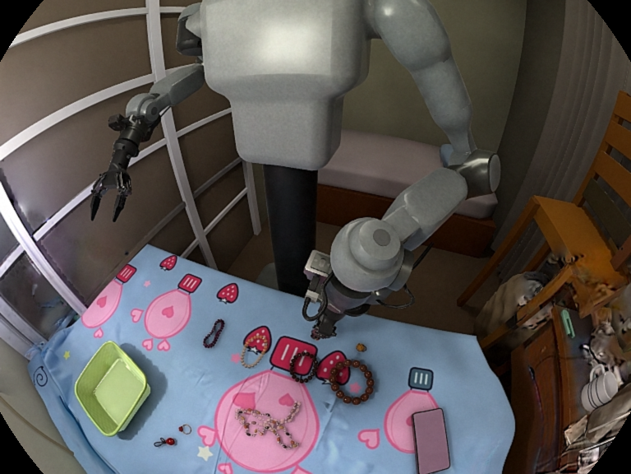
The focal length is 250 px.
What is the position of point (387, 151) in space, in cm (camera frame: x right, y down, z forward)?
(58.4, -69.8, 188.2)

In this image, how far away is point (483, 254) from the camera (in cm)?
170.8

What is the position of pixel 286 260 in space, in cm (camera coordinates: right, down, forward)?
(-8.1, 6.5, 68.4)

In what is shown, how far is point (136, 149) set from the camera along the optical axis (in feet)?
1.554

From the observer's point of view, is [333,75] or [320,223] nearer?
[333,75]

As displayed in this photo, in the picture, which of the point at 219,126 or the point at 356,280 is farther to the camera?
the point at 219,126

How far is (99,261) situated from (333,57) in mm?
934

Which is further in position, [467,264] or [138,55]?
[467,264]

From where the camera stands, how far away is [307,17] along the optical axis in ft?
0.866

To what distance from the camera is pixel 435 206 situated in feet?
1.044

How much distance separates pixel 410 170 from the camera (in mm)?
1625

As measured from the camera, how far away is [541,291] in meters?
0.591

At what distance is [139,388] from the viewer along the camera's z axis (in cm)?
39.0

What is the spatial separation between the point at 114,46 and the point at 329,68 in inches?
30.64

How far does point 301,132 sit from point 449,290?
149.0cm

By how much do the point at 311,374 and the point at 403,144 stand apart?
2.090 metres

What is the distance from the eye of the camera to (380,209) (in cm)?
171.1
